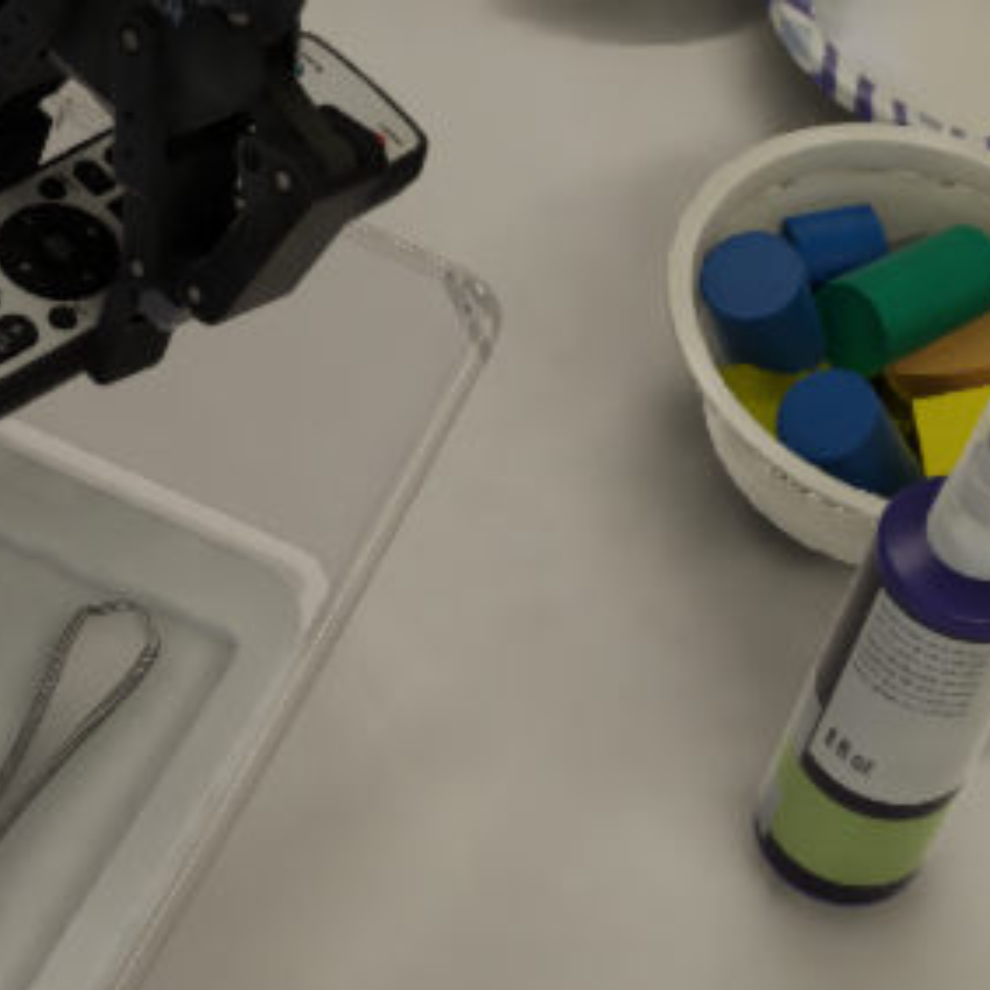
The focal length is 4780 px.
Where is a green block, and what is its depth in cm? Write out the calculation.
Position in the image: (862, 337)
Opposite edges: (891, 255), (930, 342)
Apparent span = sqrt((930 - 891)^2 + (342 - 255)^2) = 95 px
True span ≈ 2.8 cm
Distance from the camera = focal length * true span / apparent span = 4780 * 2.8 / 95 = 140.9 cm
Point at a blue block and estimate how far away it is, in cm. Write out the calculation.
Position in the image: (760, 306)
Opposite edges: (739, 234), (780, 373)
Apparent span = sqrt((780 - 739)^2 + (373 - 234)^2) = 145 px
True span ≈ 4.3 cm
Distance from the camera = focal length * true span / apparent span = 4780 * 4.3 / 145 = 141.8 cm
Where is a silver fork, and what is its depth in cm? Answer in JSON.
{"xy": [89, 669], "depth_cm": 115.7}
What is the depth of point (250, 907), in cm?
128.5
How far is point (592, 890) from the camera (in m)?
1.320
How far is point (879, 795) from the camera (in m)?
1.294
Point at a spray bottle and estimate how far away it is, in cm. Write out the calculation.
Position in the image: (841, 799)
Opposite edges: (819, 655), (989, 730)
Apparent span = sqrt((989 - 819)^2 + (730 - 655)^2) = 186 px
True span ≈ 5.0 cm
Distance from the camera = focal length * true span / apparent span = 4780 * 5.0 / 186 = 128.5 cm
